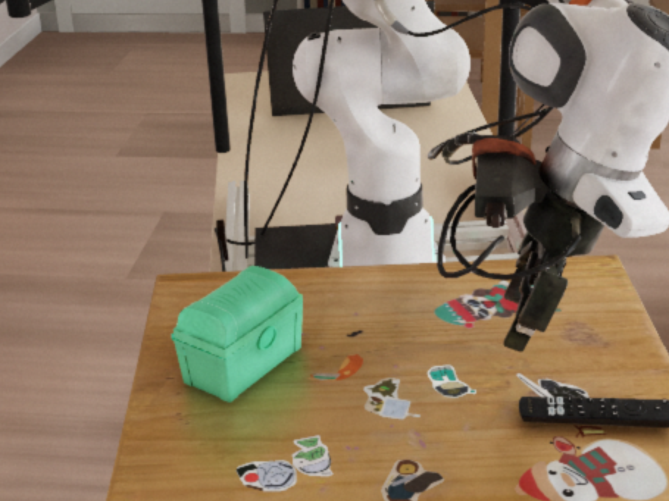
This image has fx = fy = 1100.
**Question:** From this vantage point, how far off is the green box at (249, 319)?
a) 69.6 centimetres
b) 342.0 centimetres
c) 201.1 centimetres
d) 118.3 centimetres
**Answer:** d) 118.3 centimetres

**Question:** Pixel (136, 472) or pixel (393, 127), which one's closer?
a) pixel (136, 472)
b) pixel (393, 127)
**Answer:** a) pixel (136, 472)

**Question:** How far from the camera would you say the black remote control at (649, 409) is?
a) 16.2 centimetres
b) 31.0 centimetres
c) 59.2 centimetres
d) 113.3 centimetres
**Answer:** d) 113.3 centimetres

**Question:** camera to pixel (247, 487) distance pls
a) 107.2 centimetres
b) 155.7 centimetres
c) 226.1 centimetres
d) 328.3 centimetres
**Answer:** a) 107.2 centimetres

